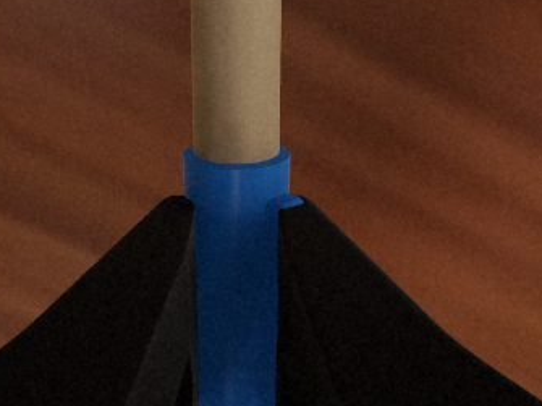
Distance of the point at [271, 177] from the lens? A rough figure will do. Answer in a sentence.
I'd estimate 7cm.
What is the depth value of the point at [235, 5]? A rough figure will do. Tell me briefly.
6cm from the camera.
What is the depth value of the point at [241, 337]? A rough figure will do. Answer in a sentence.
I'd say 7cm.
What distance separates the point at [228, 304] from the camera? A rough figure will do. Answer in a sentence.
It's about 7cm away.
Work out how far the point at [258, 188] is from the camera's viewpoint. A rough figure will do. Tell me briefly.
Approximately 7cm.
